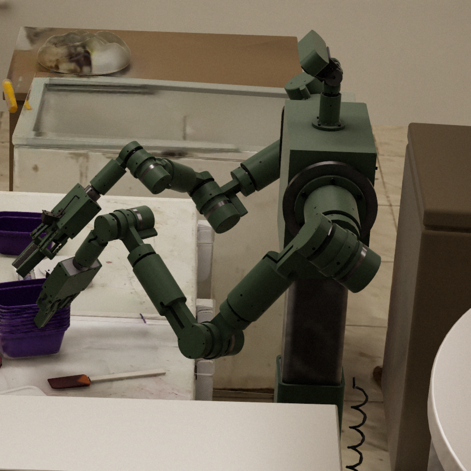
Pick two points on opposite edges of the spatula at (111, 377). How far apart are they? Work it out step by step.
True span ≈ 25.4 cm
Endpoints: (49, 383), (165, 372)
Span in the image = √((165 − 49)² + (383 − 372)²) = 117 px
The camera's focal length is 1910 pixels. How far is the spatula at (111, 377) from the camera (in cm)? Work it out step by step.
Depth = focal length × true span ÷ span in the image = 1910 × 25.4 ÷ 117 = 414.6 cm
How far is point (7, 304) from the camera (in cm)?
418.2
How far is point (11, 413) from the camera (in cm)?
261.9
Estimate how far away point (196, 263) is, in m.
4.631
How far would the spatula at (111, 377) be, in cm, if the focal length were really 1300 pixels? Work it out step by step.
Depth = focal length × true span ÷ span in the image = 1300 × 25.4 ÷ 117 = 282.2 cm
